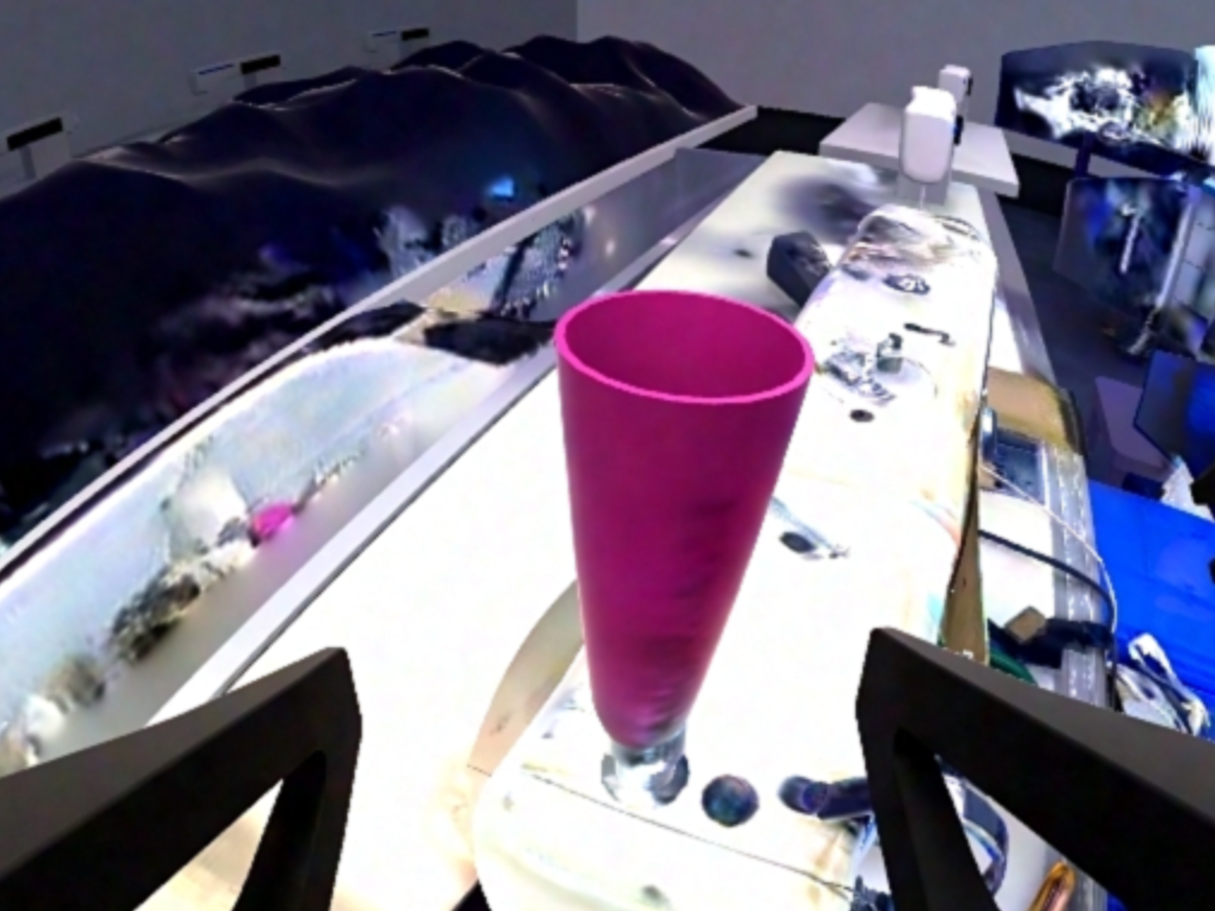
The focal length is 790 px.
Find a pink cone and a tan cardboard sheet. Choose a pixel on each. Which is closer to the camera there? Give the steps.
Pink cone: at (643, 511), depth: about 10.7 cm
Tan cardboard sheet: at (1041, 406), depth: about 77.8 cm
Depths: 10.7 < 77.8
Closer to the camera: pink cone
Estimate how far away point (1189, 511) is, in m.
1.041
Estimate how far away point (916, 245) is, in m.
0.473
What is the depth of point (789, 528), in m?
0.239
